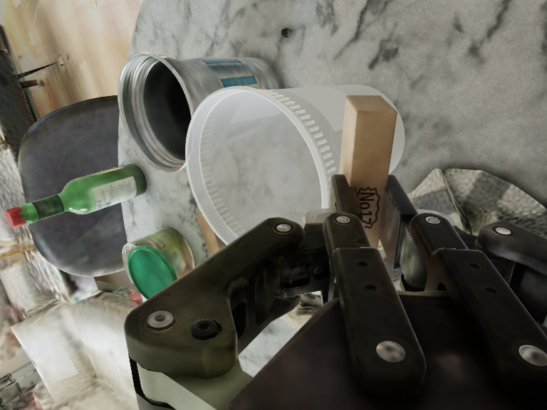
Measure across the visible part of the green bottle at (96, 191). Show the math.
True size ≈ 16.2 cm
Edge pixels: (20, 214), (145, 177)
Apparent size = √((145 − 20)² + (214 − 177)²) = 130 px
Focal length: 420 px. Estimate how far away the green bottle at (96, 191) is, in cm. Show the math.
Depth = focal length × true size / apparent size = 420 × 16.2 / 130 = 52.3 cm
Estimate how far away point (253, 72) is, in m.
0.363
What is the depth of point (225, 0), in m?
0.401
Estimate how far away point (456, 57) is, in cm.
28.5
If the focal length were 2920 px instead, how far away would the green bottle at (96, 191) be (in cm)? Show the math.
Depth = focal length × true size / apparent size = 2920 × 16.2 / 130 = 363.9 cm
